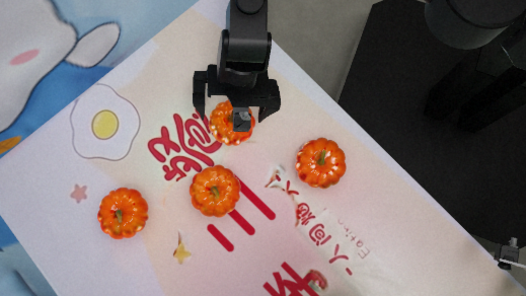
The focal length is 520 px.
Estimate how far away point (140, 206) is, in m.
0.860
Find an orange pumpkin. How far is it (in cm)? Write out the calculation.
Location: (129, 209)
Edges: (103, 233), (141, 195)
Apparent size = √((141 − 103)² + (233 − 195)²) = 54 px
Physical size ≈ 8.5 cm
Depth = focal length × physical size ÷ apparent size = 520 × 8.5 ÷ 54 = 81.9 cm
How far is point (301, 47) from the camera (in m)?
1.790
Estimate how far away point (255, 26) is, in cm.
77.4
